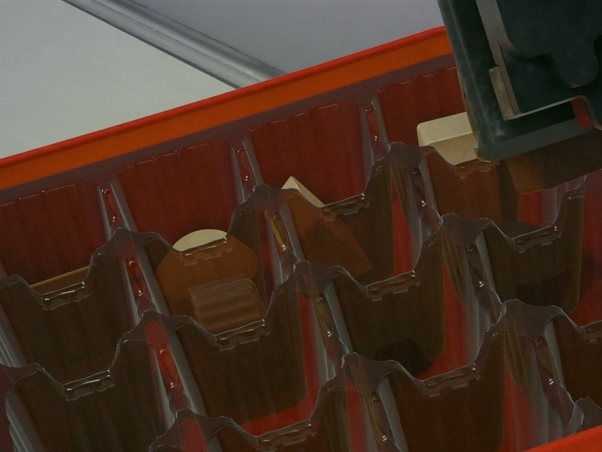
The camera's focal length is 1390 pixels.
> Calculate the distance from the red chocolate box at (404, 48) to the spot at pixel (495, 29). Round it.
21cm
> Calculate the distance from the spot at pixel (193, 81) to the spot at pixel (79, 89). Round it.
5cm
> Calculate the distance from the spot at pixel (507, 112) to the spot at pixel (52, 165). Round it.
22cm
> Calculate the distance from the spot at pixel (163, 2) to the spot at pixel (593, 27). Round it.
46cm
> Would you say the spot at pixel (193, 81) or the red chocolate box at (404, 48) is farther from the camera?
the spot at pixel (193, 81)
> Which of these two is further from the camera: the spot at pixel (495, 29), the spot at pixel (79, 89)?
the spot at pixel (79, 89)
> depth from camera for the spot at pixel (593, 27)
Round it.
22cm
